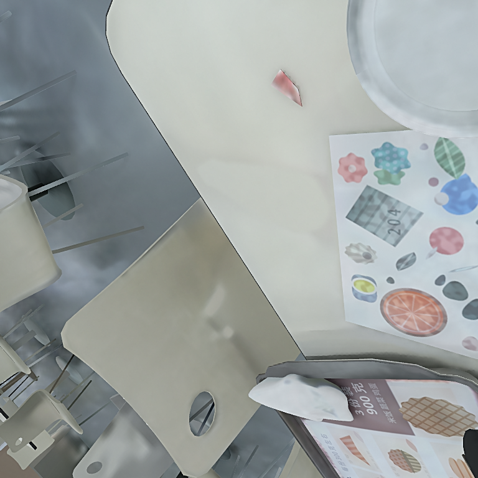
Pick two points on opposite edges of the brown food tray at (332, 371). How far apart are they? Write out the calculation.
True span ≈ 23.5 cm
Opposite edges: (266, 369), (474, 377)
Span in the image = sqrt((474 - 266)^2 + (377 - 369)^2) = 208 px
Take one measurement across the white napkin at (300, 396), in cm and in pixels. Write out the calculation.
True span ≈ 12.5 cm
Opposite edges: (252, 389), (347, 404)
Span in the image = sqrt((347 - 252)^2 + (404 - 389)^2) = 96 px
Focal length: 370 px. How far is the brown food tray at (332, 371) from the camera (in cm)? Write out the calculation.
Depth = focal length * true span / span in the image = 370 * 23.5 / 208 = 41.8 cm
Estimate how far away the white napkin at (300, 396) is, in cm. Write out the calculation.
Depth = focal length * true span / span in the image = 370 * 12.5 / 96 = 48.2 cm
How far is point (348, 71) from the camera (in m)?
0.270
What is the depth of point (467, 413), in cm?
37.3
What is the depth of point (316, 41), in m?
0.270
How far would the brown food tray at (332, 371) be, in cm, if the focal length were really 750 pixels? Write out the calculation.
Depth = focal length * true span / span in the image = 750 * 23.5 / 208 = 84.7 cm
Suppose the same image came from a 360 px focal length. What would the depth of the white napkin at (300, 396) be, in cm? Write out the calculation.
Depth = focal length * true span / span in the image = 360 * 12.5 / 96 = 46.9 cm
